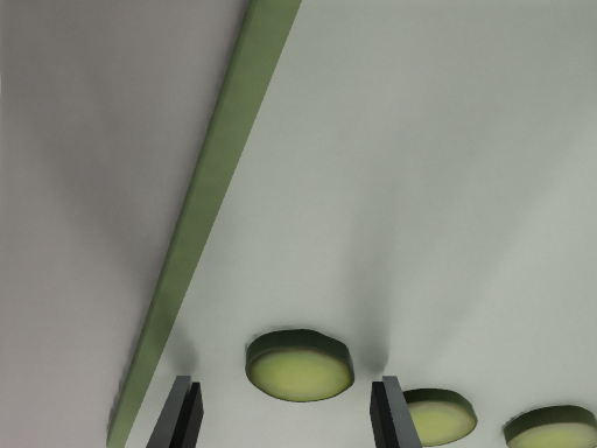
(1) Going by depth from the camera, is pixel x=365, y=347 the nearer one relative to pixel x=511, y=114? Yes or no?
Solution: No
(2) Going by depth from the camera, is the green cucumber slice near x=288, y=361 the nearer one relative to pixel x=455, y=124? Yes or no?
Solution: No
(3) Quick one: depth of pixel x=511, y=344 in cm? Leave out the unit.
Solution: 12.0
